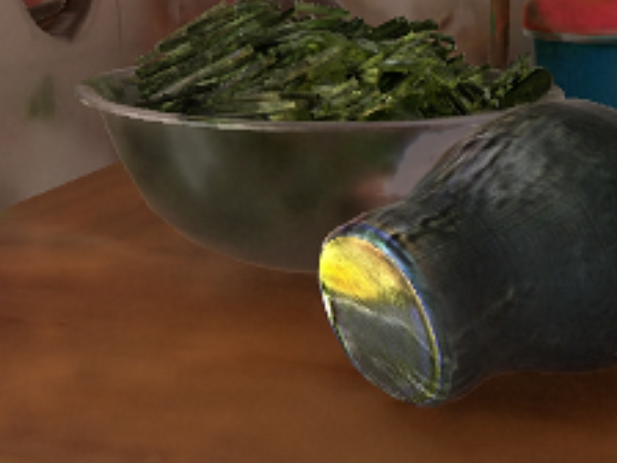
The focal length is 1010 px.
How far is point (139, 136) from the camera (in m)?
0.45
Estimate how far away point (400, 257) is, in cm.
30.3
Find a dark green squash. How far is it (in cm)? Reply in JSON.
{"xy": [425, 274], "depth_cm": 29.9}
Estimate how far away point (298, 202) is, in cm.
42.1
